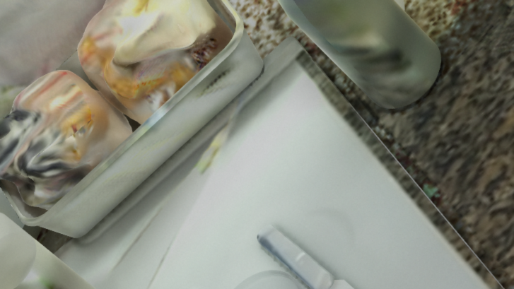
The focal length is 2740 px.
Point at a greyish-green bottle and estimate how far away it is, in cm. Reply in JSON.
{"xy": [372, 32], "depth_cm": 206.8}
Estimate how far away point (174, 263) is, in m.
2.193
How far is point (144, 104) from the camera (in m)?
2.246
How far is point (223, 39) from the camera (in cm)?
221.6
